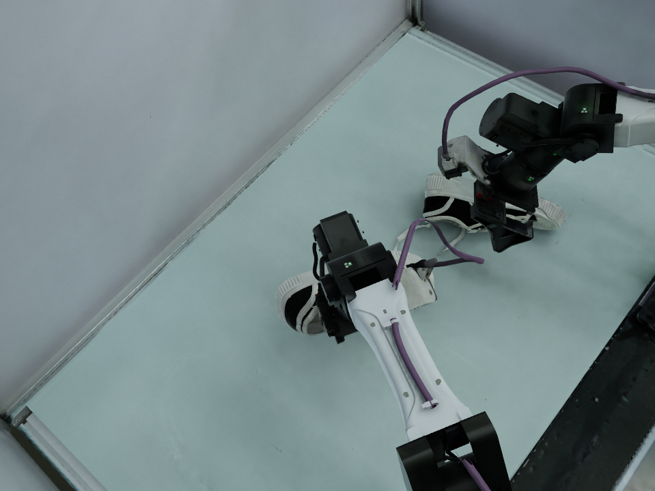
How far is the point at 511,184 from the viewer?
39.17 inches

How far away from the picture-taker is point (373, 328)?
2.416ft

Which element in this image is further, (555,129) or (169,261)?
(169,261)

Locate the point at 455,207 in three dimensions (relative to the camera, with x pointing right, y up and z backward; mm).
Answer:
(223, 67, -1240)

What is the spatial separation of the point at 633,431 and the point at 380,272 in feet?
1.897

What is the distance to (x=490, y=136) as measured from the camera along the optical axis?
93.5 cm

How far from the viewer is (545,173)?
0.971 m

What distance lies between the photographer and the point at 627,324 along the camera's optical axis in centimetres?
117.7

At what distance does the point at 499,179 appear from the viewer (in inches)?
39.61

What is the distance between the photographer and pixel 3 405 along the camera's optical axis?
124.6cm

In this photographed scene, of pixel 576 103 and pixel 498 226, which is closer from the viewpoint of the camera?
pixel 576 103

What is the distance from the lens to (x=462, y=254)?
34.59 inches

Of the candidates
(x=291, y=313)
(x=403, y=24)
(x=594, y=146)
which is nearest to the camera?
(x=594, y=146)

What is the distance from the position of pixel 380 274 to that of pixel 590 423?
0.540 meters

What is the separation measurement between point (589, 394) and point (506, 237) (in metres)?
0.298

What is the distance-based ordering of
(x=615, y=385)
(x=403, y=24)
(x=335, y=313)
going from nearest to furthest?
(x=335, y=313) < (x=615, y=385) < (x=403, y=24)

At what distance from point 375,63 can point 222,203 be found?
0.477m

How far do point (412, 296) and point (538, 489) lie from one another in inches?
14.72

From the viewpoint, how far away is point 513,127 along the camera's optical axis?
92.2cm

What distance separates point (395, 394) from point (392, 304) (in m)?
0.094

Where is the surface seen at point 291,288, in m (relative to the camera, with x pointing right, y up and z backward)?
(-0.053, -0.064, -1.056)

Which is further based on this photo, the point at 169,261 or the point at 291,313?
the point at 169,261

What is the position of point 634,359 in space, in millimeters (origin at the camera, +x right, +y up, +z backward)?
(494, -184, -1146)
